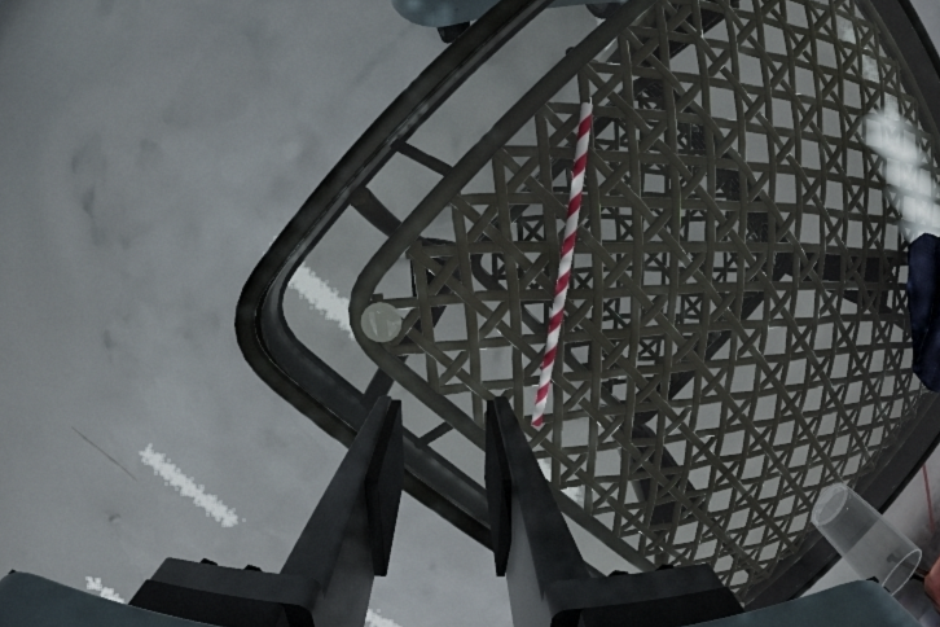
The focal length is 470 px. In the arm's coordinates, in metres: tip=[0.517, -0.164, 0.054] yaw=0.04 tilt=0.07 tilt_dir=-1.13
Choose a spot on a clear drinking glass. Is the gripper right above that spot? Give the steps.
Clear drinking glass: pixel (831, 513)
Going straight down, the gripper lands at: (440, 325)
Offset right in the picture ≈ 0.368 m
Offset up in the picture ≈ -0.168 m
Picture right, in the arm's axes = (cos(yaw), sin(yaw)) = (cos(0.04), sin(0.04)) = (0.999, 0.040)
Picture up, in the arm's axes = (-sin(yaw), cos(yaw)) = (-0.040, 0.999)
Move = offset right × picture right + offset up × picture up = 0.368 × (0.999, 0.040) + (-0.168) × (-0.040, 0.999) = (0.374, -0.153) m
Goal = tip + move = (0.517, -0.164) + (0.374, -0.153) = (0.891, -0.317) m
Distance to move = √(0.374² + (-0.153)²) = 0.404 m
Lined up (within 0.02 m)? 0.404 ≥ 0.02, so no
